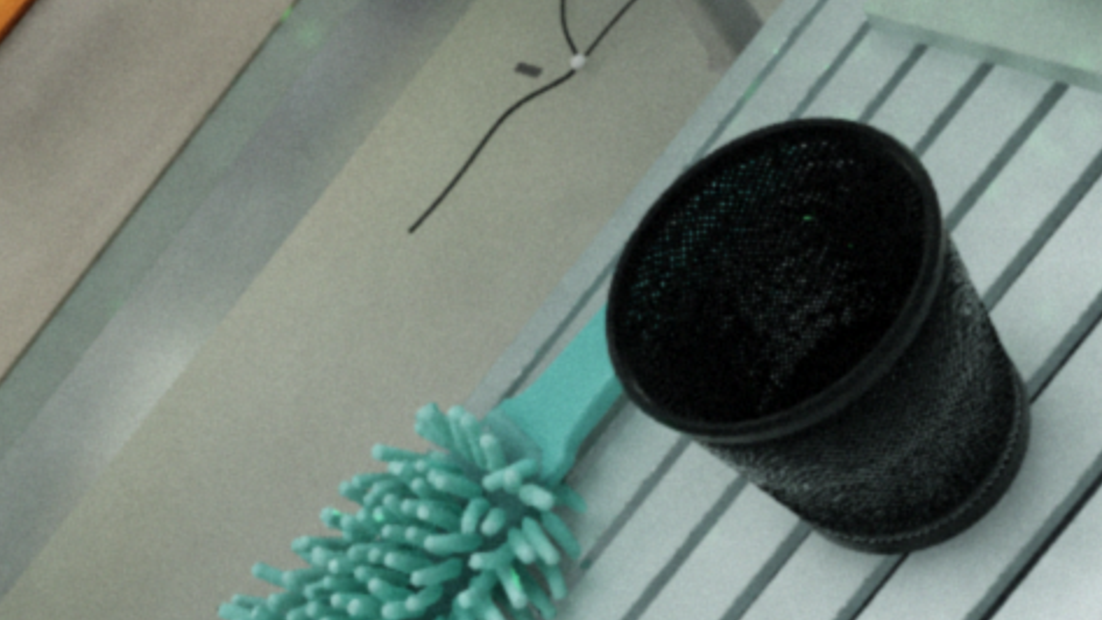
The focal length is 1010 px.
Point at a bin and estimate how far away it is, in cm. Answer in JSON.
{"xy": [870, 474], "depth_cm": 24.4}
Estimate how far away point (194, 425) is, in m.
1.985
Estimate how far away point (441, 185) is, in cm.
184.8
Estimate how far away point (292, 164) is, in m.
2.224
